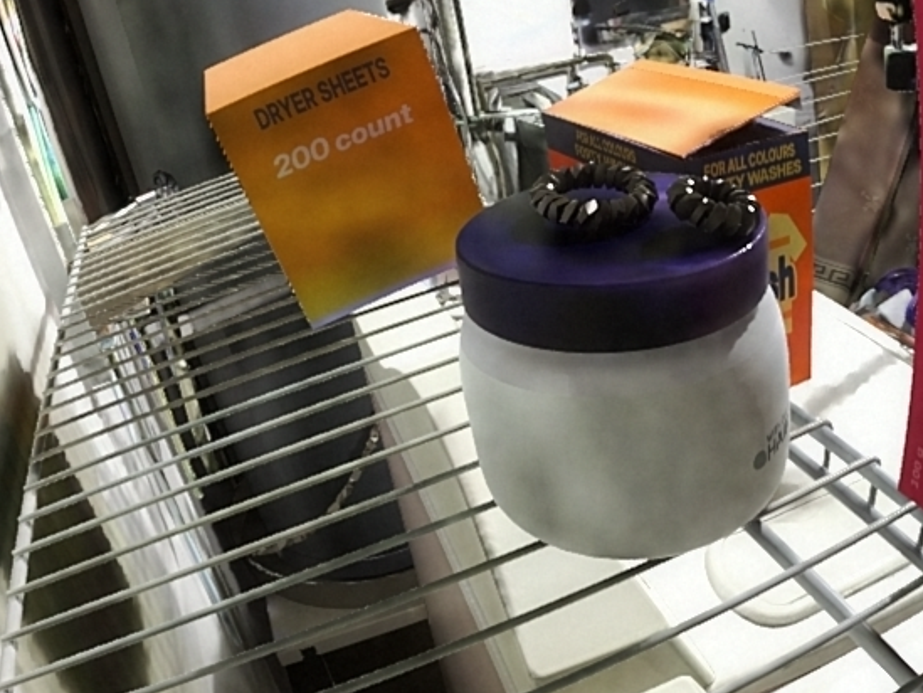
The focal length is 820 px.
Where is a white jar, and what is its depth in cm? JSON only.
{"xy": [717, 449], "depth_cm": 20.0}
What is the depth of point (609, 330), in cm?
19.0
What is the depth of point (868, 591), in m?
0.553
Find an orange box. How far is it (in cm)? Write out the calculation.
Pixel: (369, 157)
Edge pixels: (250, 203), (452, 114)
Span in the image = √((452 - 250)² + (203 - 114)²) = 221 px
True span ≈ 10.3 cm
Distance from the camera = focal length · true span / span in the image = 820 · 10.3 / 221 = 38.2 cm
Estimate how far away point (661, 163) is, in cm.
67.2
